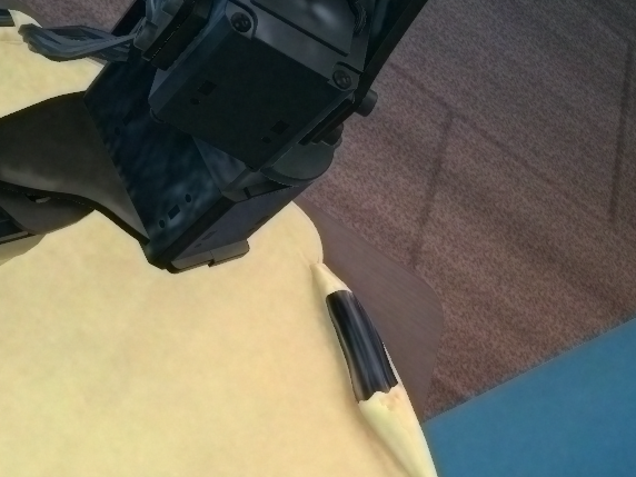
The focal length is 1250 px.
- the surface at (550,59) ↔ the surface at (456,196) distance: 0.469 m
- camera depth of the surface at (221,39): 0.226 m
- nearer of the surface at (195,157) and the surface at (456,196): the surface at (195,157)
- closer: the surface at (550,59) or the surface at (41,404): the surface at (41,404)
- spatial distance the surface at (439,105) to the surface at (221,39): 1.750 m
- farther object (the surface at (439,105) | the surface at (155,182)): the surface at (439,105)
